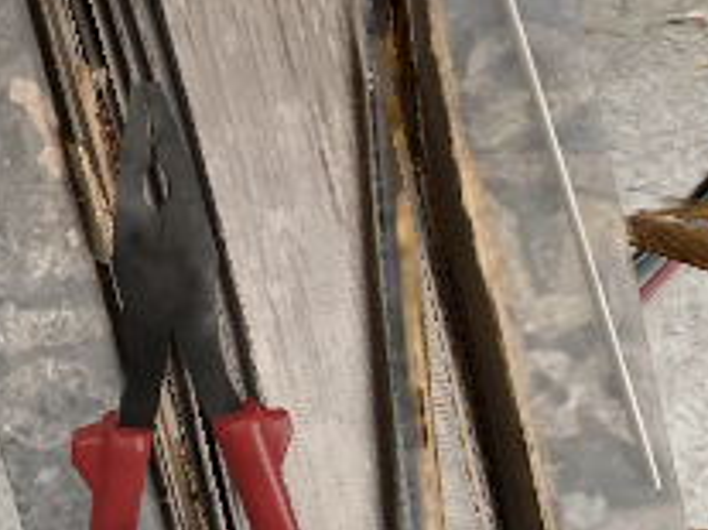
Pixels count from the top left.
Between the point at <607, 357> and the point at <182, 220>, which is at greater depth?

The point at <607, 357>, by depth.

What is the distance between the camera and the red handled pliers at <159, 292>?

Its depth is about 15.1 centimeters.

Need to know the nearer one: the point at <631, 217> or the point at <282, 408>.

the point at <282, 408>

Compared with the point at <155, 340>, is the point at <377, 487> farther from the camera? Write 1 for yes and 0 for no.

1

